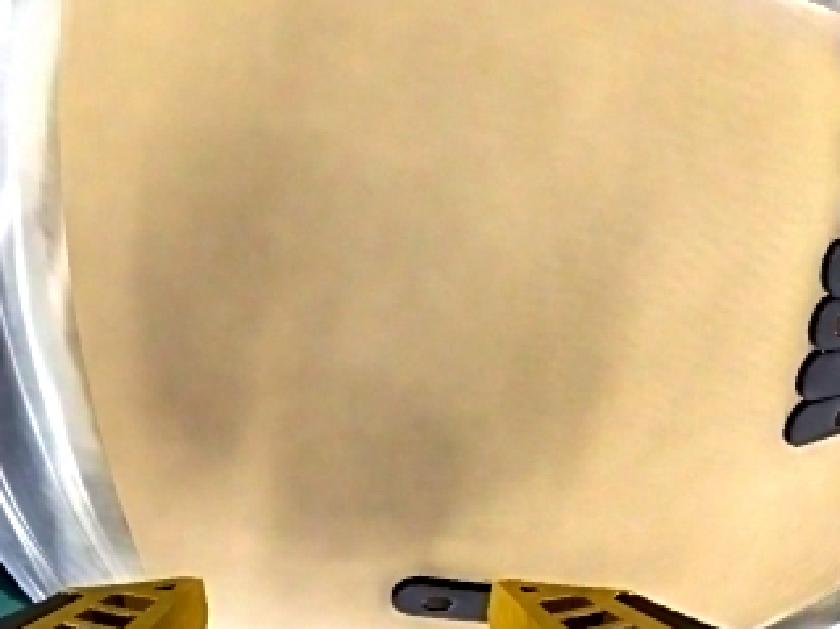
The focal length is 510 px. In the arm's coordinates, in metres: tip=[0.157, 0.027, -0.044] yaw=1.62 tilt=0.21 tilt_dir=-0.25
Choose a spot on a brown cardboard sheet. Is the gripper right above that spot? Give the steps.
Brown cardboard sheet: at (541, 222)
Where the gripper would land: (356, 513)
Gap right in the image ≈ 0.047 m
Gap up in the image ≈ 0.093 m
Image right, in the arm's axes = (cos(yaw), sin(yaw)) = (cos(1.62), sin(1.62)) = (-0.049, 0.999)
Image up, in the arm's axes = (-sin(yaw), cos(yaw)) = (-0.999, -0.049)
Move = gap right · image right + gap up · image up = 0.047 · (-0.049, 0.999) + 0.093 · (-0.999, -0.049) = (-0.095, 0.042) m
Goal = tip + move = (0.157, 0.027) + (-0.095, 0.042) = (0.062, 0.069) m
Length of the move = √((-0.095)² + 0.042²) = 0.104 m
Lined up (within 0.02 m)? 0.104 ≥ 0.02, so no
